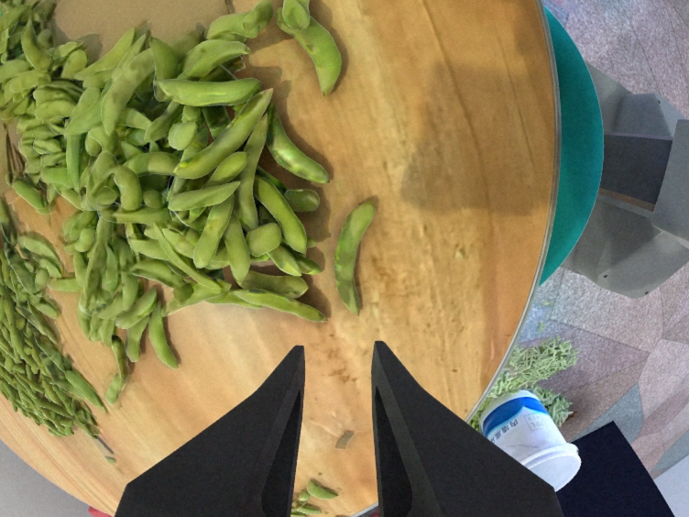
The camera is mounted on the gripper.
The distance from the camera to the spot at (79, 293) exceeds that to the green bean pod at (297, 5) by 9.0 centimeters.
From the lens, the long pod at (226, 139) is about 15.3 centimeters away.
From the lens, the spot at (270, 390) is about 7.6 centimeters away.
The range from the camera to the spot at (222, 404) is 25.1 centimeters.
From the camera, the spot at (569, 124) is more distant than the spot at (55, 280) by 7.1 centimeters.
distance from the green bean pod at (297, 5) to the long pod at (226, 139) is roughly 7.8 centimeters
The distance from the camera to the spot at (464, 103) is 16.7 centimeters.
